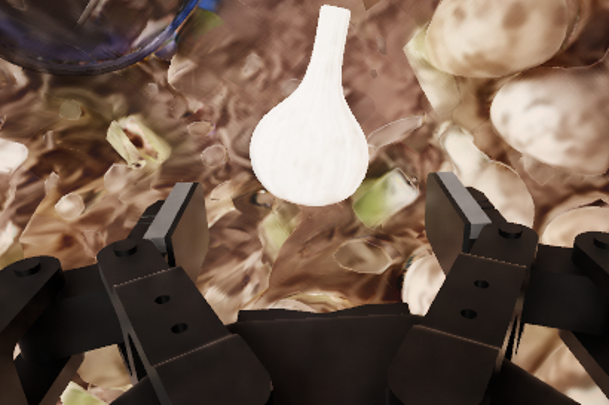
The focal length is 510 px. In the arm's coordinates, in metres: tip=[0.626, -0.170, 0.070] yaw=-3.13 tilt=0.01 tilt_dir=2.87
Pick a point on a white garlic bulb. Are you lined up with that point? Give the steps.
White garlic bulb: pixel (315, 122)
Where the gripper would land: (313, 167)
Error right in the picture ≈ 0.001 m
Error up in the picture ≈ 0.015 m
Picture right, in the arm's axes = (cos(yaw), sin(yaw)) = (cos(-3.13), sin(-3.13)) = (-1.000, -0.012)
Picture up, in the arm's axes = (-sin(yaw), cos(yaw)) = (0.012, -1.000)
Move = error right × picture right + error up × picture up = 0.001 × (-1.000, -0.012) + 0.015 × (0.012, -1.000) = (-0.001, -0.015) m
Goal = tip + move = (0.626, -0.170) + (-0.001, -0.015) = (0.625, -0.185) m
Distance to move = √((-0.001)² + (-0.015)²) = 0.015 m
Lined up (within 0.02 m)? 0.015 < 0.02, so yes
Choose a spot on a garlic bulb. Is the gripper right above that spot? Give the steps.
Garlic bulb: pixel (554, 119)
Where the gripper would land: (313, 167)
Error right in the picture ≈ 0.090 m
Error up in the picture ≈ 0.012 m
Picture right, in the arm's axes = (cos(yaw), sin(yaw)) = (cos(-3.13), sin(-3.13)) = (-1.000, -0.012)
Picture up, in the arm's axes = (-sin(yaw), cos(yaw)) = (0.012, -1.000)
Move = error right × picture right + error up × picture up = 0.090 × (-1.000, -0.012) + 0.012 × (0.012, -1.000) = (-0.090, -0.013) m
Goal = tip + move = (0.626, -0.170) + (-0.090, -0.013) = (0.536, -0.183) m
Distance to move = √((-0.090)² + (-0.013)²) = 0.091 m
Lined up (within 0.02 m)? 0.091 ≥ 0.02, so no
